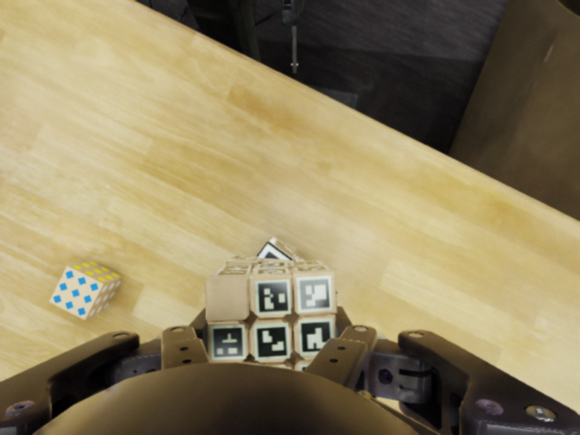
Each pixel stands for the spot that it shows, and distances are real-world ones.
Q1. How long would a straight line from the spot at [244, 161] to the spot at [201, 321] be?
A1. about 15.6 centimeters

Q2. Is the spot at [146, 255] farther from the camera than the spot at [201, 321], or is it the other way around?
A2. the spot at [146, 255]

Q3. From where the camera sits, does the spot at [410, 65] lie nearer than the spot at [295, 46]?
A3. no

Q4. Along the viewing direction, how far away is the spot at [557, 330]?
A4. about 27.1 centimeters

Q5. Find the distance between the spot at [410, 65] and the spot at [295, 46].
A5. about 72.6 centimeters

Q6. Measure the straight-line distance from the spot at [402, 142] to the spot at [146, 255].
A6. about 22.8 centimeters

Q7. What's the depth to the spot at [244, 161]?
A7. about 27.0 centimeters

